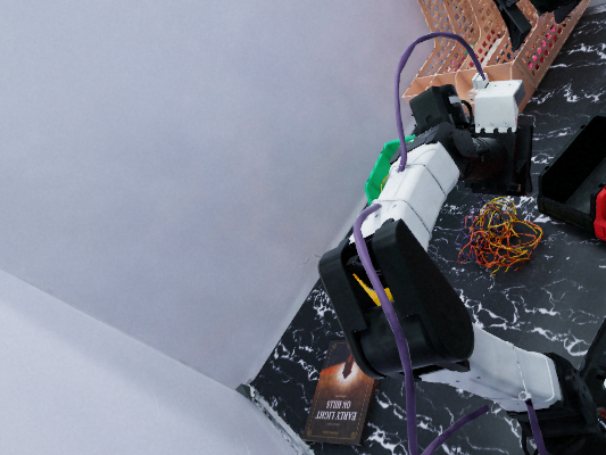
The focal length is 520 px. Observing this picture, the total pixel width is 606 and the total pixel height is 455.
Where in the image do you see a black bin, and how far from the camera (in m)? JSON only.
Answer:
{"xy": [586, 166], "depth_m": 0.873}

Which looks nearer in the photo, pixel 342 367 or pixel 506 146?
pixel 506 146

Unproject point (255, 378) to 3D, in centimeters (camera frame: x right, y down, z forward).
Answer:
(-11.6, 36.7, 126.8)

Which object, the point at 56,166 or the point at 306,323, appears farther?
the point at 306,323

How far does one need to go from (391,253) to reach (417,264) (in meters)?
0.024

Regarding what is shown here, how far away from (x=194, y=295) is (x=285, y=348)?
0.252m

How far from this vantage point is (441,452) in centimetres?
78.8

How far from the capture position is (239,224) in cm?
122.3

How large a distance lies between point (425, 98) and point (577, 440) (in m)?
0.444

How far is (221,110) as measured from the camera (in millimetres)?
1174

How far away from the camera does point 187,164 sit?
3.770 feet

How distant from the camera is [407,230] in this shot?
428 mm

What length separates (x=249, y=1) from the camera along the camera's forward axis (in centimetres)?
118.2

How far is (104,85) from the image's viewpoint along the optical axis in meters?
1.051

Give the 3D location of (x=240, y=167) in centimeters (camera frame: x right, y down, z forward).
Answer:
(-14.5, -13.9, 120.8)

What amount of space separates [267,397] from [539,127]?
826mm

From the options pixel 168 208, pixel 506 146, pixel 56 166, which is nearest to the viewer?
pixel 506 146

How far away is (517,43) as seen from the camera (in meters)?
0.910
